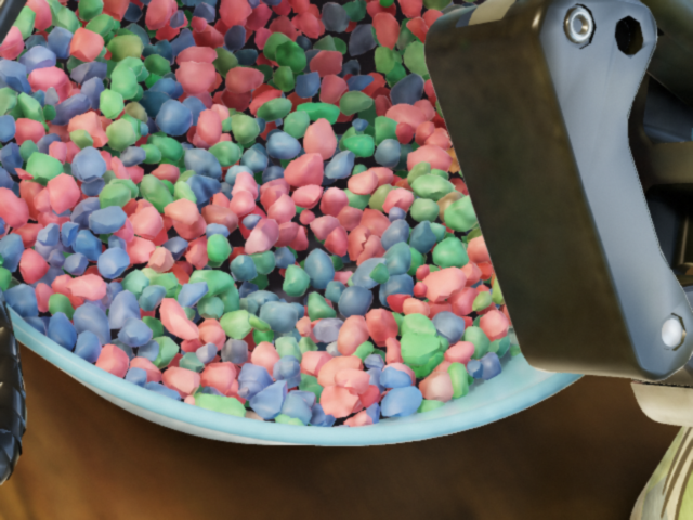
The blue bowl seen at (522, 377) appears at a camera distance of 31.3 centimeters.
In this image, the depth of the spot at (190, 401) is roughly 30.7 centimeters.
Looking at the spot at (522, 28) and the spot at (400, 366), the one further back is the spot at (400, 366).
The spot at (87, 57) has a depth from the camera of 34.0 centimeters.
